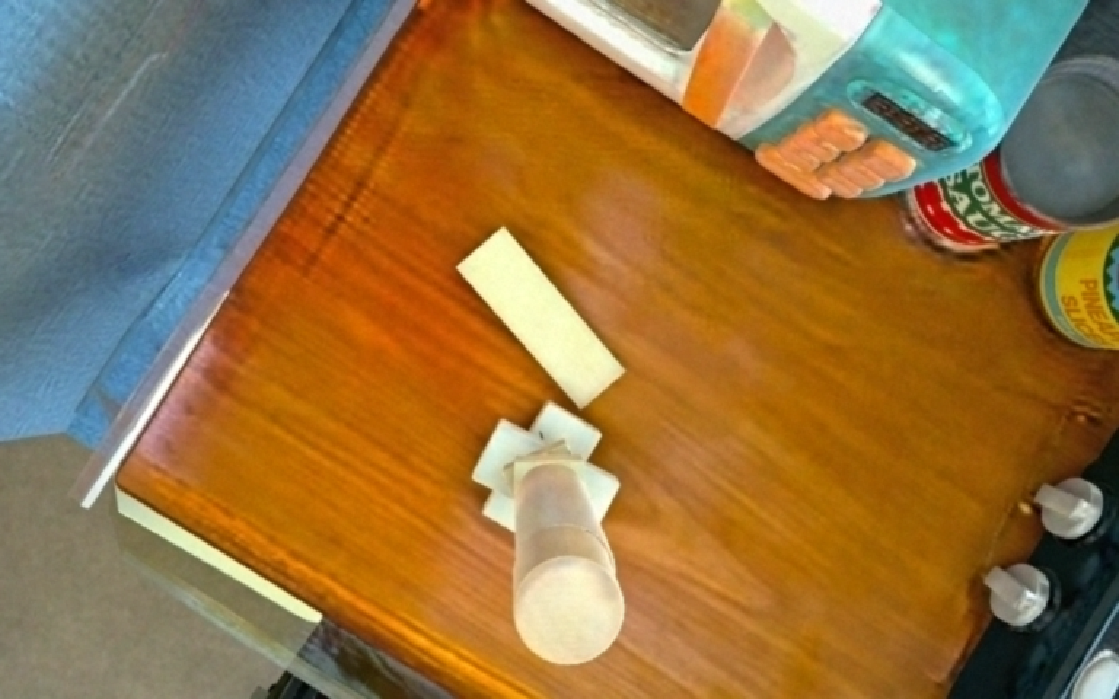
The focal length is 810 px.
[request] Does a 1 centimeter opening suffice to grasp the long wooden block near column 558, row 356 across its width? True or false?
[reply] false
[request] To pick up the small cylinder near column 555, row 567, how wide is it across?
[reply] around 2.9 centimeters
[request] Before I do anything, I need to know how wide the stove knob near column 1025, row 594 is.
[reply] around 2.9 centimeters
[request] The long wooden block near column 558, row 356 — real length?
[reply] around 9.1 centimeters
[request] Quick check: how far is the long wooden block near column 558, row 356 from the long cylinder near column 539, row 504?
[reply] around 12.3 centimeters
